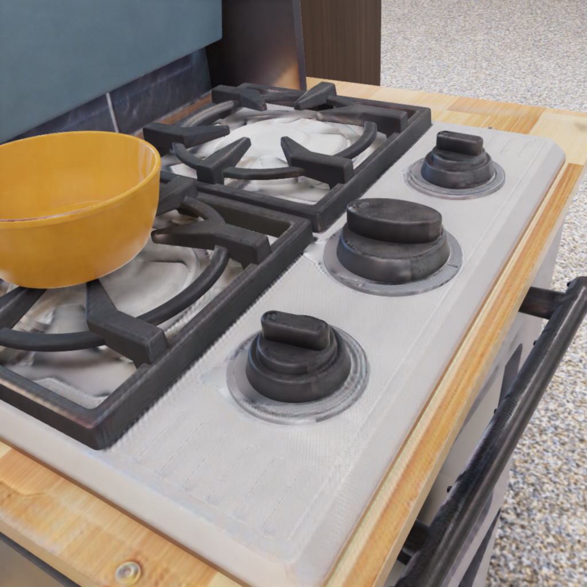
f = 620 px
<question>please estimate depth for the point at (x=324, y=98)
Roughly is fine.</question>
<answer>0.38 metres</answer>
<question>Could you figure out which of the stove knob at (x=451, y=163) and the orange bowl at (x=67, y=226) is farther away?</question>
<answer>the stove knob</answer>
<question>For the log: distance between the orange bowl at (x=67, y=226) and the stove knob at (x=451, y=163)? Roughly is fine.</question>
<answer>0.18 metres</answer>
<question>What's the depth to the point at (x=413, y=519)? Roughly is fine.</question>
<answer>0.19 metres</answer>
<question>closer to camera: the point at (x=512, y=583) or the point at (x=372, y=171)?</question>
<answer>the point at (x=372, y=171)</answer>
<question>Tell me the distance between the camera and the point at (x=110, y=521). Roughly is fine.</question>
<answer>0.19 metres</answer>
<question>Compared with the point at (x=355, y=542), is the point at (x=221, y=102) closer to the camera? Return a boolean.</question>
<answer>false</answer>
